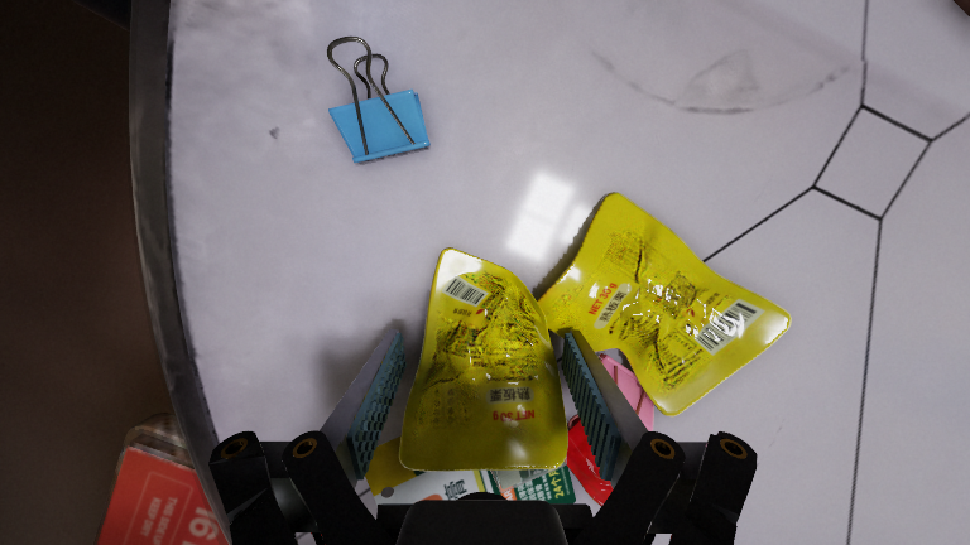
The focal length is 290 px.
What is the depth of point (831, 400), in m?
0.18
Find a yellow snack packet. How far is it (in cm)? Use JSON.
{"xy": [486, 370], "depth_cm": 14.9}
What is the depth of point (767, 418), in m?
0.18
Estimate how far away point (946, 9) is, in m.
0.14
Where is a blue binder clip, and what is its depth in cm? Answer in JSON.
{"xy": [402, 131], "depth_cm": 14.2}
